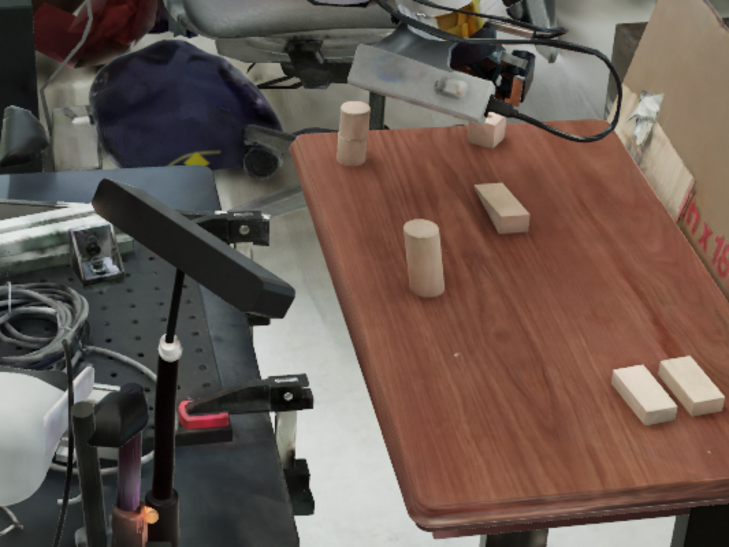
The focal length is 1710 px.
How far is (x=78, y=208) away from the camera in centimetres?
159.0

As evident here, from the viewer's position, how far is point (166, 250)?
1.110 metres

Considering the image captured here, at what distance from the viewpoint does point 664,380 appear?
4.693 feet

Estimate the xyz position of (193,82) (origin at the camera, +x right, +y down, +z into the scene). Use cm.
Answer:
(-32.1, -35.9, 322.2)

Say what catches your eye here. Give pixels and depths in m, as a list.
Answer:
- long wooden block (516, 218): 1.614 m
- short wooden cylinder (348, 149): 1.707 m
- tall wooden cylinder (426, 252): 1.501 m

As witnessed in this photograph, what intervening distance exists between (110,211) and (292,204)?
172.6 centimetres

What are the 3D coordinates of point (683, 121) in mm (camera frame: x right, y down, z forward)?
(320, -153, 1720)

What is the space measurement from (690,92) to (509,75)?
0.220 meters

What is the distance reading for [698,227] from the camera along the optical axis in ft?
5.429

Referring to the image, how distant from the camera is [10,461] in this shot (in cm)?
117.2

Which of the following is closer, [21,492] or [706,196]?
[21,492]

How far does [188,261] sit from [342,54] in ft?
4.821

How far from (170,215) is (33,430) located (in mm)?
184

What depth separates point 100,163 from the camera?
3.161m

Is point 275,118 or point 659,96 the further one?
point 275,118

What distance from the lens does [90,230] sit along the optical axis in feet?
5.126

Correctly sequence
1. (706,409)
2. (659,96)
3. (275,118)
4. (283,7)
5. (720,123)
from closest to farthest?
(706,409) → (720,123) → (659,96) → (283,7) → (275,118)

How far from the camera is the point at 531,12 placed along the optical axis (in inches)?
99.58
